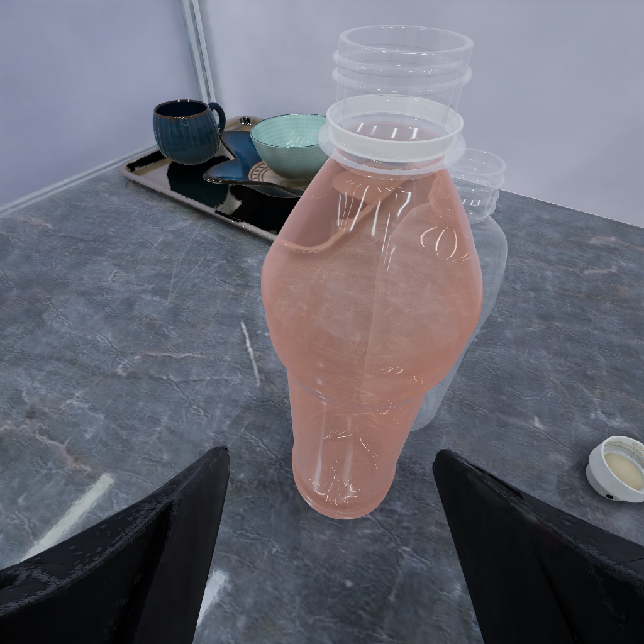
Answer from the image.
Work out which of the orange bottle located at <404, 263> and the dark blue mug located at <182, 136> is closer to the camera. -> the orange bottle
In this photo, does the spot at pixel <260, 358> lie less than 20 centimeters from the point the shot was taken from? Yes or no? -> no
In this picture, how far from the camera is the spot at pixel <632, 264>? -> 38.1 centimeters
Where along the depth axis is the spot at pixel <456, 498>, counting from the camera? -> 11.1 centimeters
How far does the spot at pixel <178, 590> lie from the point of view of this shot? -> 8.4 centimeters
